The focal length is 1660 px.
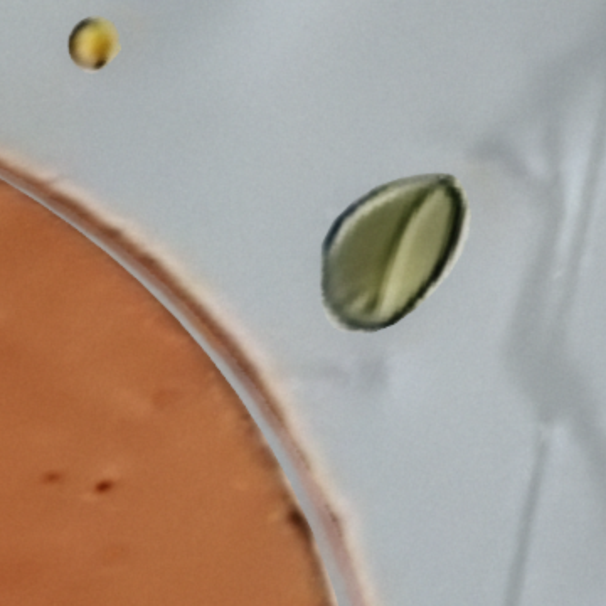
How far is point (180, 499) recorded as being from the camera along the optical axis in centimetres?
41.3

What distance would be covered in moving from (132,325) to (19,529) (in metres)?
0.065

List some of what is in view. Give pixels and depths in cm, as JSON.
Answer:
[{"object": "fallen leaf", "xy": [382, 231], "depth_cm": 46.9}]

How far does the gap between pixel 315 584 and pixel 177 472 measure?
47 millimetres

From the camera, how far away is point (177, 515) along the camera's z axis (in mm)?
410

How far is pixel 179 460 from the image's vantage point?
420mm

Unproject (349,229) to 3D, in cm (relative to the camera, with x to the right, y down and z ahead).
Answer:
(1.3, -2.1, 47.0)

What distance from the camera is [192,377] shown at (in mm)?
435

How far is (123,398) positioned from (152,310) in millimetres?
29

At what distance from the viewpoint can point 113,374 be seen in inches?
17.22

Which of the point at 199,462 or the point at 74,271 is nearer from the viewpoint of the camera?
the point at 199,462

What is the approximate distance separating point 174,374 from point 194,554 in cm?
5.4

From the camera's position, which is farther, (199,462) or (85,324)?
(85,324)

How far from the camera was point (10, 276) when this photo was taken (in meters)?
0.460

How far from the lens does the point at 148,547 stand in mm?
405

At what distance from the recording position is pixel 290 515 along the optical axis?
408 millimetres

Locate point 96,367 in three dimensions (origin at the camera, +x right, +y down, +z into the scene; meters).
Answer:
(-0.054, 0.017, 0.439)
